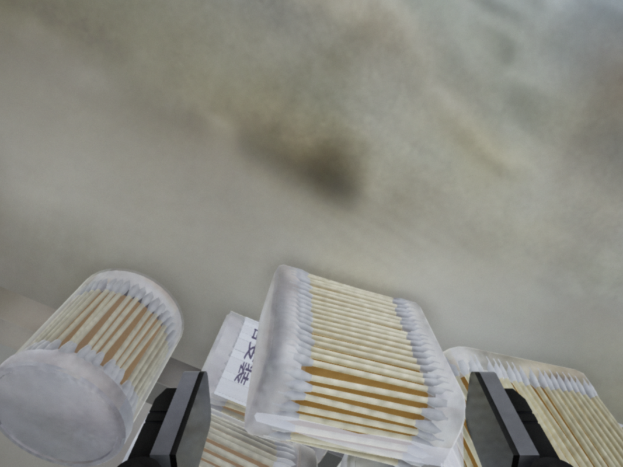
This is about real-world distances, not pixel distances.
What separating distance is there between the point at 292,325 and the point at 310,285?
0.142 feet

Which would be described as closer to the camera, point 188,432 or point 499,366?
point 188,432

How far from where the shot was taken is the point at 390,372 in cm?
18.7

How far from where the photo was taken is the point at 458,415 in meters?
0.182

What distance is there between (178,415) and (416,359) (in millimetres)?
102

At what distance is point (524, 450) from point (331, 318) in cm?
10.0

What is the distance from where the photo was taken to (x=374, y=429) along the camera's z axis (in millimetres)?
183

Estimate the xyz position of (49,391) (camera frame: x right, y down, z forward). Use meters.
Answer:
(-0.103, 0.062, 0.198)

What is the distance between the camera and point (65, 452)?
0.705ft

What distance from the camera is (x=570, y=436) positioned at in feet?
0.667

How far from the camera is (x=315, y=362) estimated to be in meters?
0.179

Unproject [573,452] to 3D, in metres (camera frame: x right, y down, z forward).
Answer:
(0.104, 0.087, 0.196)

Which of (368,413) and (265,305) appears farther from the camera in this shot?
(265,305)

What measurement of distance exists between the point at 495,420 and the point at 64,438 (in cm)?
17.4

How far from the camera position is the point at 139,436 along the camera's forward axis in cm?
13.8

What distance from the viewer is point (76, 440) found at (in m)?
0.210

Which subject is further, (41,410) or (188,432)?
(41,410)
